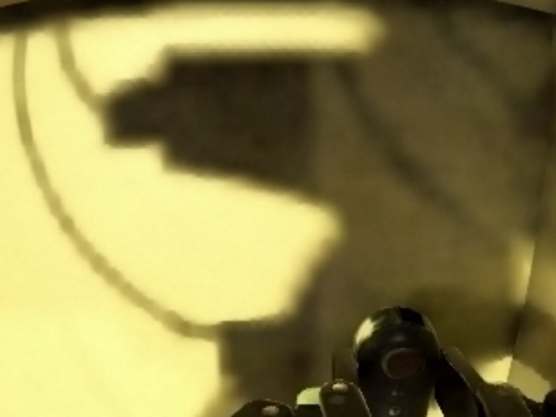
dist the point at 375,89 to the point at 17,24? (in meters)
0.14 m
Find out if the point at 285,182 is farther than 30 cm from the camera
No.
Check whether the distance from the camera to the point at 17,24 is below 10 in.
Yes.
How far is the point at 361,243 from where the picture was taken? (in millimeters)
About 164 mm.
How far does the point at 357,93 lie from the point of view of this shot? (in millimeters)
150 mm from the camera.
